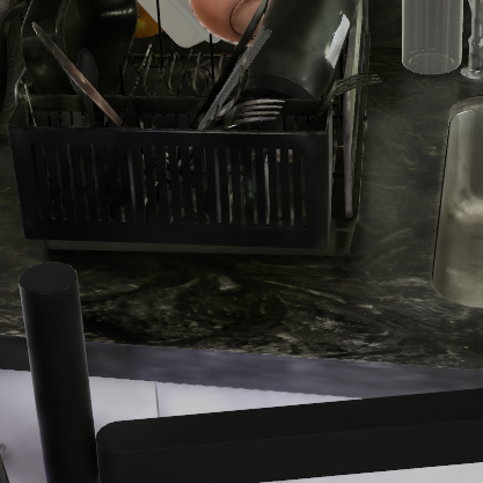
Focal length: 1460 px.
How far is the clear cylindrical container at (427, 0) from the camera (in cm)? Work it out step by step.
Physical size ≈ 6.4 cm
Edges: (402, 0), (463, 0)
Apparent size = 463 − 402 = 61 px
Distance = focal length × physical size / apparent size = 1460 × 6.4 / 61 = 153.2 cm
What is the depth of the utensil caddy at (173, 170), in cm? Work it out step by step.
Physical size ≈ 26.3 cm
Edges: (14, 168), (331, 173)
Apparent size = √((331 − 14)² + (173 − 168)²) = 317 px
Distance = focal length × physical size / apparent size = 1460 × 26.3 / 317 = 121.1 cm
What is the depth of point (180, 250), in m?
1.311
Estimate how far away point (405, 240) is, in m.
1.297
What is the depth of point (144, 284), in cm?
127.3
